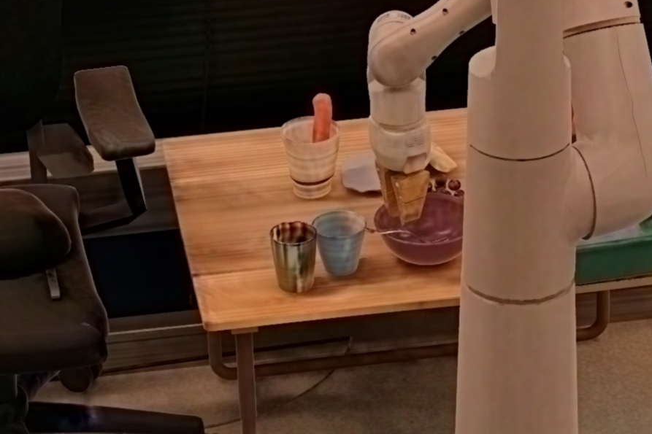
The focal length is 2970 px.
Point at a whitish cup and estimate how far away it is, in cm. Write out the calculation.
Location: (309, 166)
Edges: (307, 115), (325, 195)
Size in pixels = sqrt((325 - 307)**2 + (195 - 115)**2) = 82 px
True size ~ 12.9 cm
Distance = focal length * true size / size in pixels = 2970 * 12.9 / 82 = 467.2 cm
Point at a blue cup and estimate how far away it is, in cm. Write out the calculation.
Location: (334, 246)
Edges: (339, 210), (339, 275)
Size in pixels = 275 - 210 = 65 px
True size ~ 10.0 cm
Distance = focal length * true size / size in pixels = 2970 * 10.0 / 65 = 456.9 cm
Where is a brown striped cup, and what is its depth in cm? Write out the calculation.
Location: (298, 258)
Edges: (293, 221), (293, 293)
Size in pixels = 293 - 221 = 72 px
True size ~ 10.8 cm
Distance = focal length * true size / size in pixels = 2970 * 10.8 / 72 = 445.5 cm
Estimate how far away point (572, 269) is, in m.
4.003
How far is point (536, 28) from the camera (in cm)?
379.1
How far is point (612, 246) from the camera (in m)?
4.360
